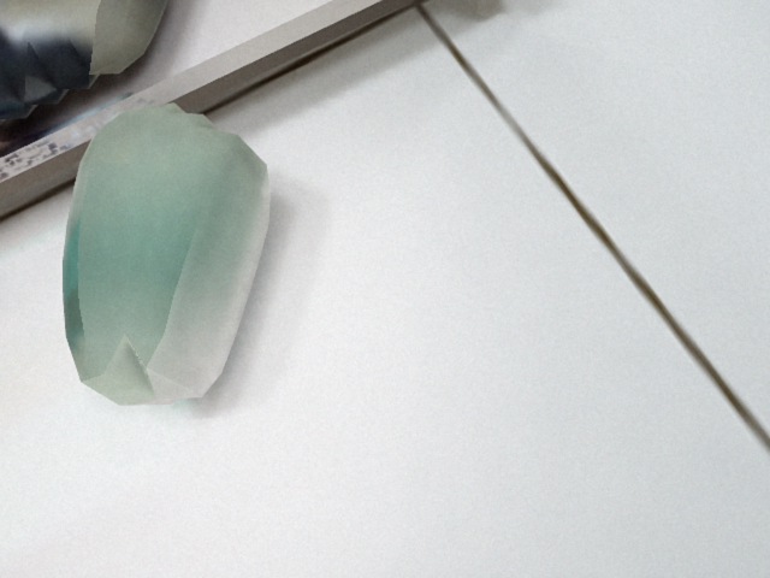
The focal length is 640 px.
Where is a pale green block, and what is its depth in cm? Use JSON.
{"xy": [195, 220], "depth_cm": 29.4}
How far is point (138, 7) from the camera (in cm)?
32.6
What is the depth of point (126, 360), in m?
0.282
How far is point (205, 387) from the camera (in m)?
0.326
